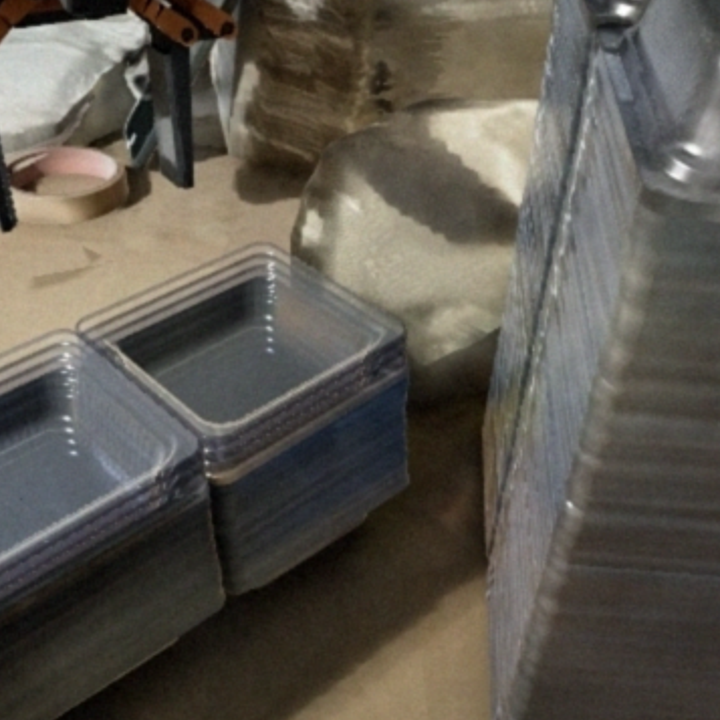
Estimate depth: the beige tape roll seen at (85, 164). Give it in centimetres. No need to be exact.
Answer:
77
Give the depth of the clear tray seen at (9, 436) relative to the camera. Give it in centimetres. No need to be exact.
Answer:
40
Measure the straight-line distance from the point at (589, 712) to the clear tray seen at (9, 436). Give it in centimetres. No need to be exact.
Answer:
25
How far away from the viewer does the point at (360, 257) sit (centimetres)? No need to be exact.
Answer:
49
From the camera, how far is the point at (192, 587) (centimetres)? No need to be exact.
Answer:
38
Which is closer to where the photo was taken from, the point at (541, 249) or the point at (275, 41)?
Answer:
point at (541, 249)
